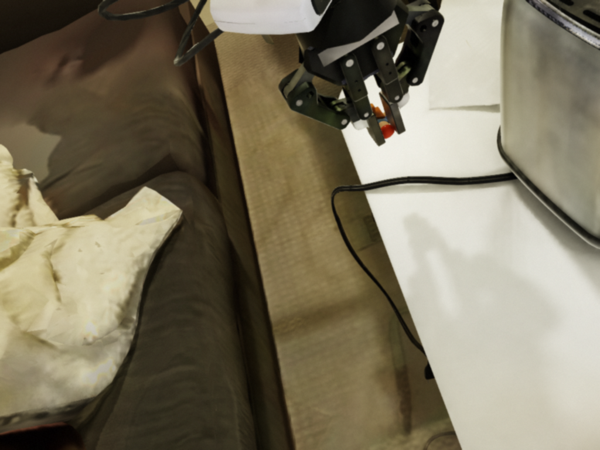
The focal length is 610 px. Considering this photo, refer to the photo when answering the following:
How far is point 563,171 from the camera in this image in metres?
0.437

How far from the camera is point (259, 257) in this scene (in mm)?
1554

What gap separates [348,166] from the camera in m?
1.612

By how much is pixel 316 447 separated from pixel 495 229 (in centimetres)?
85.9

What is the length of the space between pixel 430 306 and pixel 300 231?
3.482 feet

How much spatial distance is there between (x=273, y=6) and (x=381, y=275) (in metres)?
1.116

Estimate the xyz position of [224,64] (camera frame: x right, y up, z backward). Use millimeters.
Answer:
(-256, 547, -2062)

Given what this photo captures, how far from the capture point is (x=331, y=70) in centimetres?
44.1

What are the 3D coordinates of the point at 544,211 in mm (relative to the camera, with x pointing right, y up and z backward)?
(204, 11, -507)

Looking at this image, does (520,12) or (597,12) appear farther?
(520,12)

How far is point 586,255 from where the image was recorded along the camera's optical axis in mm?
474

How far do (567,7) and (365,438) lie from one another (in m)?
1.008

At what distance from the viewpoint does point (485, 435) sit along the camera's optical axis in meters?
0.430

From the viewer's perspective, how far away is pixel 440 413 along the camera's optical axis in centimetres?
118.2

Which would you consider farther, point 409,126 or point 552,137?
point 409,126

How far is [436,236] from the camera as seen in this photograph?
20.92 inches

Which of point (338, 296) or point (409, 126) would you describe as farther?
point (338, 296)
